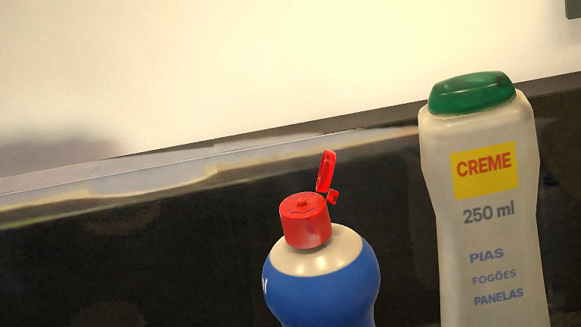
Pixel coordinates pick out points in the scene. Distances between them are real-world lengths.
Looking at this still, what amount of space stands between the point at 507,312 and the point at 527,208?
80 mm

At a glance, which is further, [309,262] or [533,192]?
[533,192]

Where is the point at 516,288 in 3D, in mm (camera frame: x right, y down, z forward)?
(150, 83, 735)

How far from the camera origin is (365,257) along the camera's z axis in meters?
0.608

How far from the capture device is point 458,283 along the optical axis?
0.731 meters

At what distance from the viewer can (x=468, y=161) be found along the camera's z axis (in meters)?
0.686

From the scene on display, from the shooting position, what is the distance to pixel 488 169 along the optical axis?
2.263ft

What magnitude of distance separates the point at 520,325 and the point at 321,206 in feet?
0.743

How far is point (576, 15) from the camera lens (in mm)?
774

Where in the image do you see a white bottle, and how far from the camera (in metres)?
(474, 221), 0.707 metres

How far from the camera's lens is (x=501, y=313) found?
29.28 inches

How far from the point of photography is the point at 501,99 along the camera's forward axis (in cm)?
67.8

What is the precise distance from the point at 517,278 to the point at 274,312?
0.198m

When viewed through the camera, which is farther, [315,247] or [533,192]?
[533,192]

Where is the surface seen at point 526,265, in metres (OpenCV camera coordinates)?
(0.155, 0.067, 0.728)

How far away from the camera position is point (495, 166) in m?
0.690

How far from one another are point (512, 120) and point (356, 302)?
0.531ft

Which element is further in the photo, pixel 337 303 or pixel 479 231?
pixel 479 231
